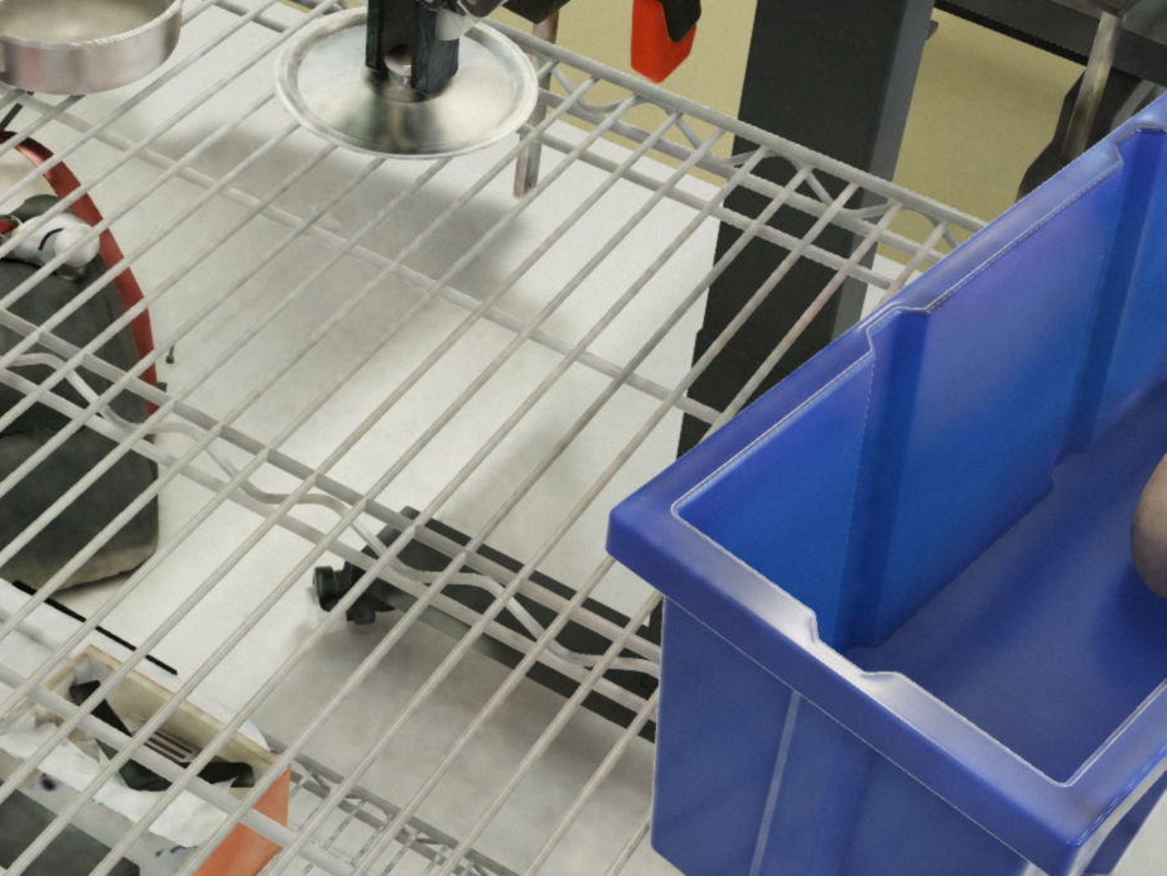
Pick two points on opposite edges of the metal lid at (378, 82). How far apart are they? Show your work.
Actual size ≈ 9.9 cm
Endpoints: (272, 69), (536, 103)
Size in the image = √((536 − 272)² + (103 − 69)²) = 266 px
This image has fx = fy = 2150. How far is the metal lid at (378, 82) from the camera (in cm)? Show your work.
Depth = focal length × actual size / size in the image = 2150 × 9.9 / 266 = 80.0 cm
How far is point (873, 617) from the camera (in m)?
0.67
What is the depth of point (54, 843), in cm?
103.4
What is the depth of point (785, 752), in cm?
53.3
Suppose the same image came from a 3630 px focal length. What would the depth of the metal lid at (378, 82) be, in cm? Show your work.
Depth = focal length × actual size / size in the image = 3630 × 9.9 / 266 = 135.1 cm
